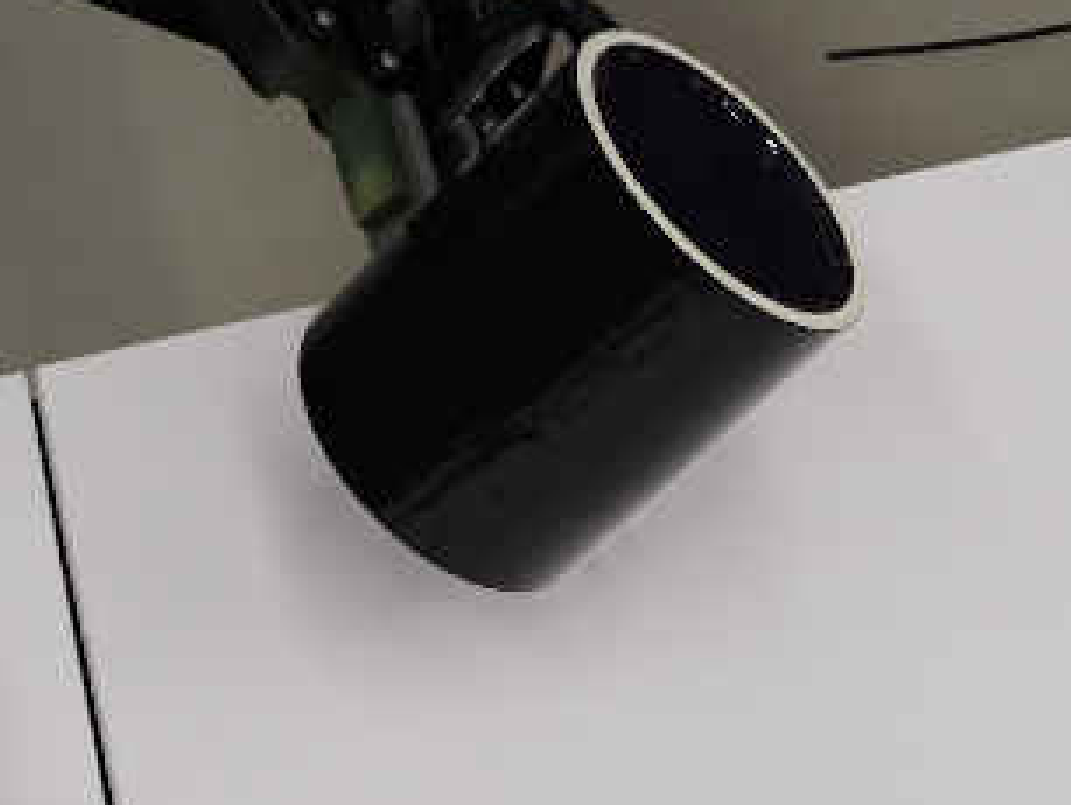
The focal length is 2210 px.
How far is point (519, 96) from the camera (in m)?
0.566
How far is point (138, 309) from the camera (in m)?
1.488
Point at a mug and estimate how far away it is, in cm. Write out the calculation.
Position in the image: (474, 432)
Edges: (336, 468), (748, 98)
Size in pixels = √((748 − 336)² + (468 − 98)²) = 554 px
Physical size ≈ 12.2 cm
Depth = focal length × physical size ÷ size in pixels = 2210 × 12.2 ÷ 554 = 48.7 cm
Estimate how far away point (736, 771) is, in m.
0.514
